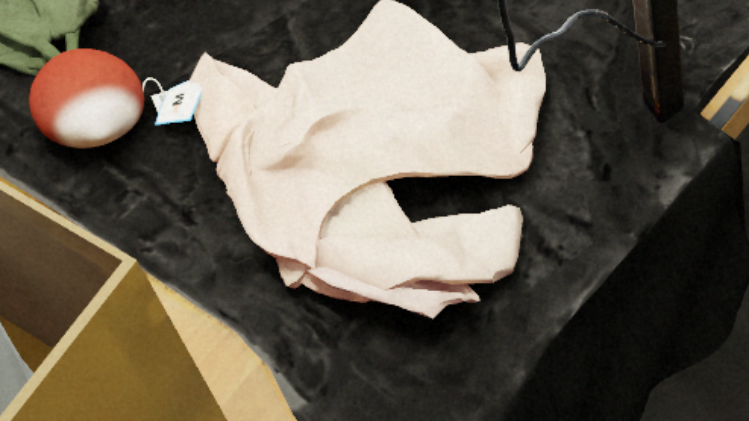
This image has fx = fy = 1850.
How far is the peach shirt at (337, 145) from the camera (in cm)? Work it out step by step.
Real size ≈ 25.0 cm
Edges: (197, 123), (515, 175)
Size in the image = sqrt((515 - 197)^2 + (175 - 123)^2) = 322 px
Distance = focal length * real size / size in the image = 1850 * 25.0 / 322 = 143.6 cm
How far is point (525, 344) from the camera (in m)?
1.28
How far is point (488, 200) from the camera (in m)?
1.35
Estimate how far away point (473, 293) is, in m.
1.29
